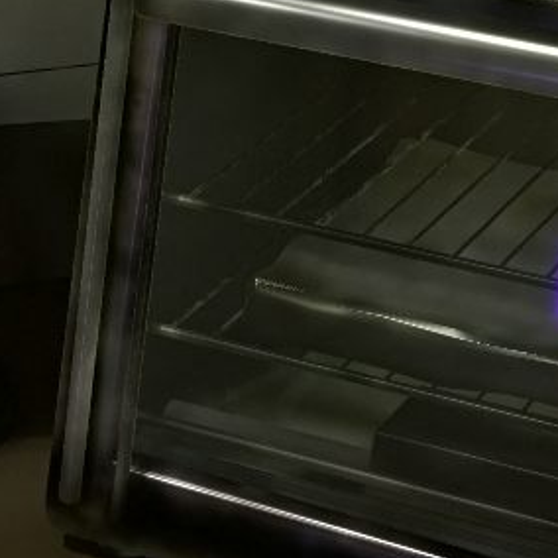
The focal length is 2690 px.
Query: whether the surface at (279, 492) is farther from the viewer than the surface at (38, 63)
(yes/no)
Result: no
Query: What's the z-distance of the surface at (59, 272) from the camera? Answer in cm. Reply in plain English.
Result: Roughly 144.1 cm.
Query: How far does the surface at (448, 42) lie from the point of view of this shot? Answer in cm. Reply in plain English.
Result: It's about 100.5 cm away.
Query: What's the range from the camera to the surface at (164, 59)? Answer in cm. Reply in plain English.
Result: It's roughly 109.8 cm from the lens.
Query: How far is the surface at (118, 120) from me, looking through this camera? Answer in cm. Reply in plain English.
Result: Close to 111.9 cm.
